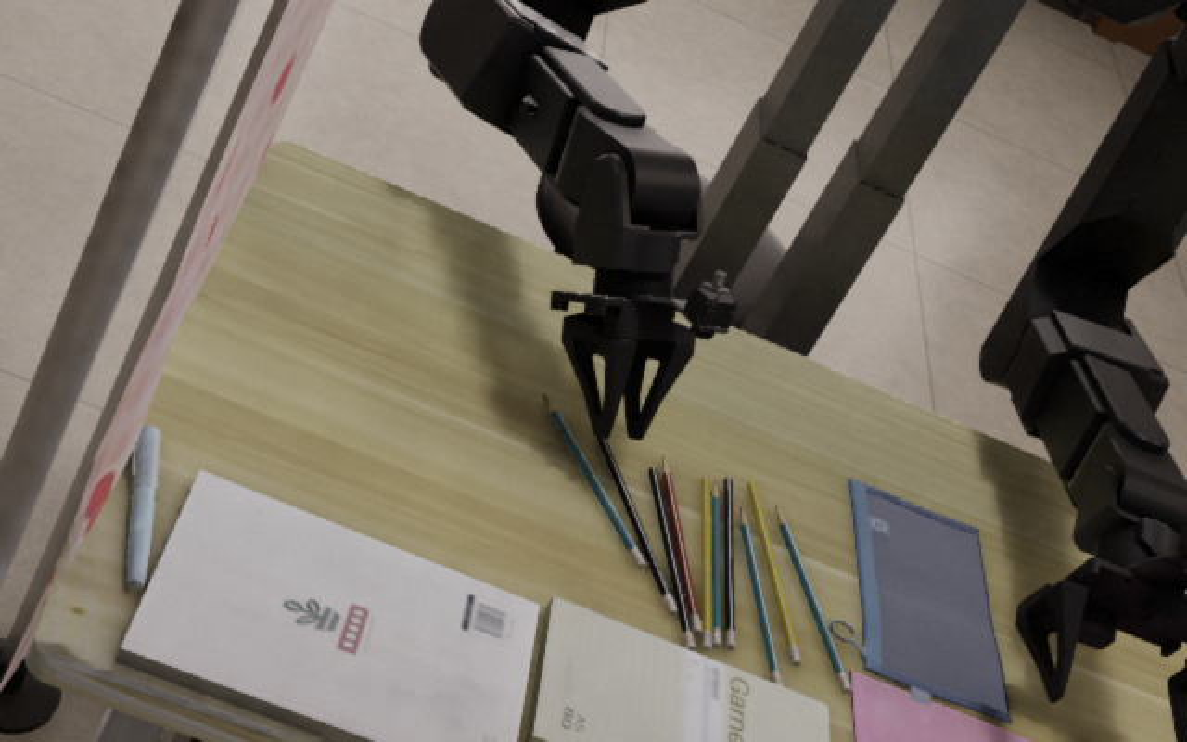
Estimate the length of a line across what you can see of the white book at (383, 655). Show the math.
Real span: about 24.2 cm
Endpoints: (157, 565), (522, 711)
Span in the image = sqrt((522 - 157)^2 + (711 - 565)^2) = 393 px
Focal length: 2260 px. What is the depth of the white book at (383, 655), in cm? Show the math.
Depth = focal length * real span / span in the image = 2260 * 24.2 / 393 = 139.2 cm
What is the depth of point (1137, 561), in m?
1.60
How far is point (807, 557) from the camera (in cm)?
169.6
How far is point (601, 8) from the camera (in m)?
1.85
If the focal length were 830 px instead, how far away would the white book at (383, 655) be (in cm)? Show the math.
Depth = focal length * real span / span in the image = 830 * 24.2 / 393 = 51.1 cm
